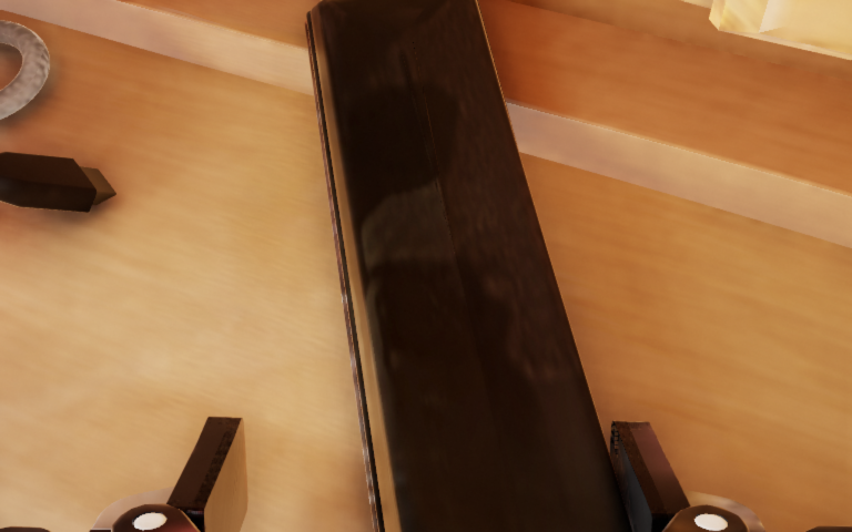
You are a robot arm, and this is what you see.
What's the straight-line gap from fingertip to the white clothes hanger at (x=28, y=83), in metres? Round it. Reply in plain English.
approx 0.16 meters
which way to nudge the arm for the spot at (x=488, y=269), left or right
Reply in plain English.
Hmm, right.
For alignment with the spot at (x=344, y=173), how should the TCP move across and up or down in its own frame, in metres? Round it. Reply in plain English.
The gripper should go 0.02 meters left and 0.05 meters up.
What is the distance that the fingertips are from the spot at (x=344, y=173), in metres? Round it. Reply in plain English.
About 0.07 meters from the spot at (x=344, y=173).
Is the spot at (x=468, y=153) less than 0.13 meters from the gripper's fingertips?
Yep
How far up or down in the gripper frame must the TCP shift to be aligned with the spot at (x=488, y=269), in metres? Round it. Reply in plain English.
Should be 0.03 meters up.
